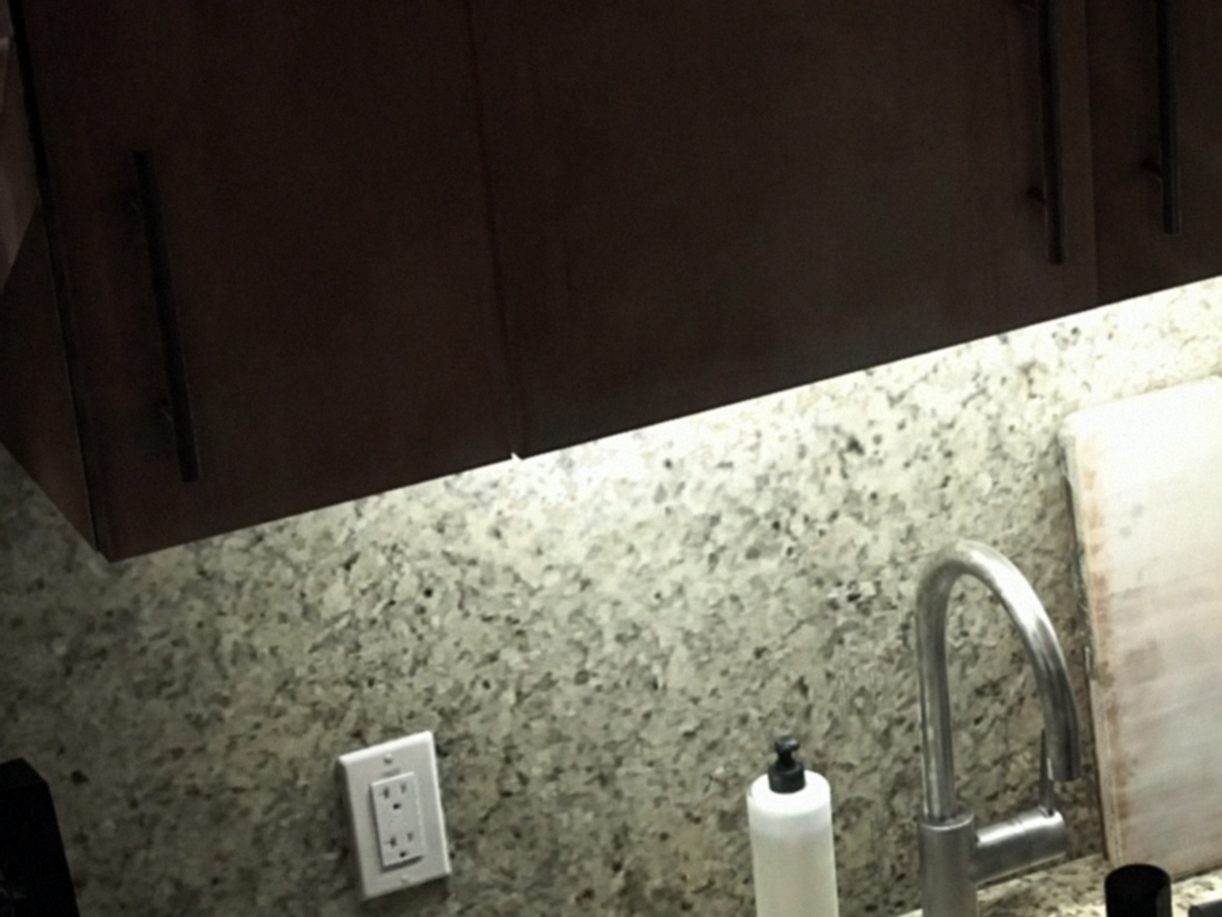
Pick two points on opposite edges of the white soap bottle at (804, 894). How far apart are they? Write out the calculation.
True size ≈ 5.8 cm
Edge pixels: (755, 898), (836, 892)
Apparent size = √((836 - 755)² + (898 - 892)²) = 81 px
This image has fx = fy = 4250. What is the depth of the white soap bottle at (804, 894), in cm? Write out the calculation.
Depth = focal length · true size / apparent size = 4250 · 5.8 / 81 = 304.3 cm
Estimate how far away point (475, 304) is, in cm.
251.1
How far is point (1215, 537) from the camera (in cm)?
315.3
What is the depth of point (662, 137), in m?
2.523
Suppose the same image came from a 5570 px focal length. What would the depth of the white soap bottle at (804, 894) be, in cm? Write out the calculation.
Depth = focal length · true size / apparent size = 5570 · 5.8 / 81 = 398.8 cm
